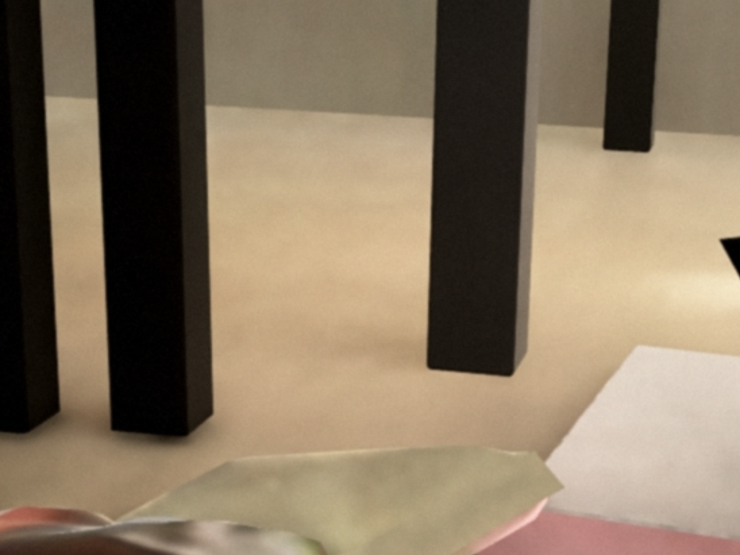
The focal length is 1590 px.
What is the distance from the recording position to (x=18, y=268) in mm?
451

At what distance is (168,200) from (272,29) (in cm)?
72.0

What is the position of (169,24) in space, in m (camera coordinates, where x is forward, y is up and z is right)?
(0.432, 0.068, -0.054)

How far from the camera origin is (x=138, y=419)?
1.510ft

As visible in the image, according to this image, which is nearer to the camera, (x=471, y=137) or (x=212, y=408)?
(x=212, y=408)

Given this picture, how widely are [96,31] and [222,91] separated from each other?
0.731 metres

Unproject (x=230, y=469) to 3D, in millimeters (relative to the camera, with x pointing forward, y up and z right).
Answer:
(357, -43, -31)

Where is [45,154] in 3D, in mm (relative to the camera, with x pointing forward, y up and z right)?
(463, 35, -94)

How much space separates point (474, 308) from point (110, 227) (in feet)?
0.435

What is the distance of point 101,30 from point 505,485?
0.608 feet

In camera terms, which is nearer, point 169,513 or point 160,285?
point 169,513

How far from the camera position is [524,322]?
540mm

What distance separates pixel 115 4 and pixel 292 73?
28.26 inches

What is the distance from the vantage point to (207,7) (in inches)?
45.45

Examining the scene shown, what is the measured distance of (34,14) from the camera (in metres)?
0.452

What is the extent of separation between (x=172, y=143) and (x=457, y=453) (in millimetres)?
148

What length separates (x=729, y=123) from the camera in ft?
3.535

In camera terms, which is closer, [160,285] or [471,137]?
[160,285]

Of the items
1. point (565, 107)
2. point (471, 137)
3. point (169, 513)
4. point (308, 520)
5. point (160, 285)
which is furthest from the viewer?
point (565, 107)

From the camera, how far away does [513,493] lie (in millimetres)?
328

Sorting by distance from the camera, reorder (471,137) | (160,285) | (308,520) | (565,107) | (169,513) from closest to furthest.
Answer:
(308,520) < (169,513) < (160,285) < (471,137) < (565,107)

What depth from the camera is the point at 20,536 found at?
0.295 meters

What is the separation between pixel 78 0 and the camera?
46.40 inches
